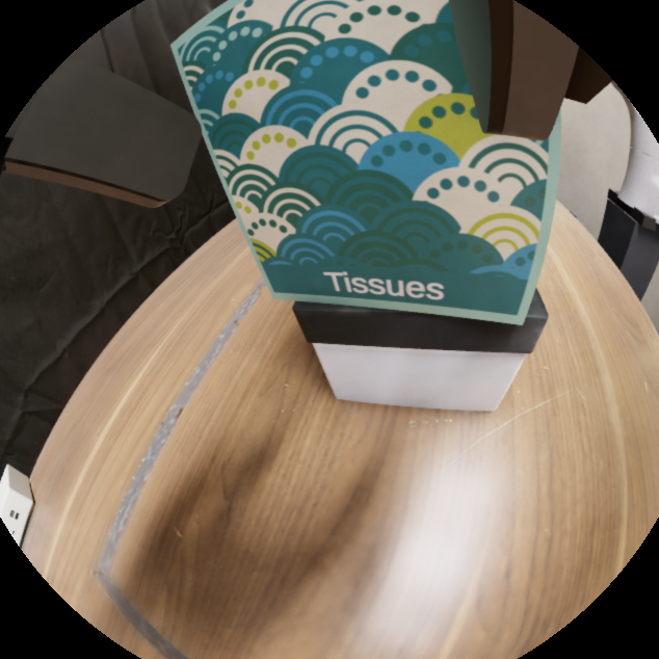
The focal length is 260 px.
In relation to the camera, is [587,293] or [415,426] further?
[587,293]

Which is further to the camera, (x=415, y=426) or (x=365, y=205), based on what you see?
(x=415, y=426)

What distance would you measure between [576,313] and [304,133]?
26.1cm

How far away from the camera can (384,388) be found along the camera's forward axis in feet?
0.486

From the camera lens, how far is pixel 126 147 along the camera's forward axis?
0.028 meters

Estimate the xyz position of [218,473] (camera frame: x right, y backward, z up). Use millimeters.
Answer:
(-77, -151, -100)

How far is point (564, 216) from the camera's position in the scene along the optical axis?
0.284m

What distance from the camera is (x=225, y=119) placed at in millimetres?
63

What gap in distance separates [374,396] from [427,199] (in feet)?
0.405

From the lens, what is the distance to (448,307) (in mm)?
89

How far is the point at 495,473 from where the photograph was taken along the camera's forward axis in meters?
0.112

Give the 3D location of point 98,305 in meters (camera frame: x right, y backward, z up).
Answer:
(-0.376, -0.305, 0.040)

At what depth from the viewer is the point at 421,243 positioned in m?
0.075

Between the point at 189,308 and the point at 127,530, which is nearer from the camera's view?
the point at 127,530

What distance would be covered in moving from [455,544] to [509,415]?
86 millimetres

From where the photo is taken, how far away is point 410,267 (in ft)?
0.273

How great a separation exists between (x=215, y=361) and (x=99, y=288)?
0.291m
